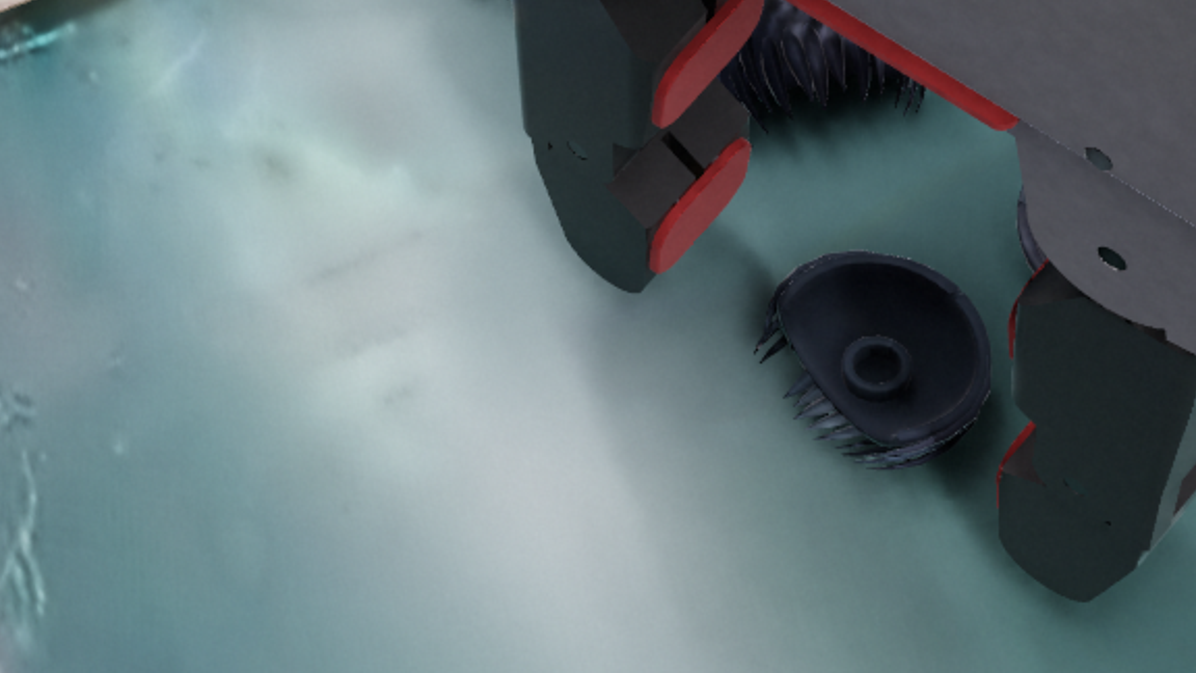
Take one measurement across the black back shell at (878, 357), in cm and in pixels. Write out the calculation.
Actual size ≈ 5.6 cm
Edges: (770, 303), (979, 408)
Apparent size = √((979 - 770)² + (408 - 303)²) = 234 px
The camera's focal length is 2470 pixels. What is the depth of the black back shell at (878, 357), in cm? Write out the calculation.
Distance from the camera = focal length × actual size / apparent size = 2470 × 5.6 / 234 = 59.1 cm
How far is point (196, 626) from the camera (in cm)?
62.0
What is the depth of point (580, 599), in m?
0.603
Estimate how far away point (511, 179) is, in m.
0.648
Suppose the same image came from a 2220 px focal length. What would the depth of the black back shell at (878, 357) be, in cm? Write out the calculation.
Distance from the camera = focal length × actual size / apparent size = 2220 × 5.6 / 234 = 53.1 cm
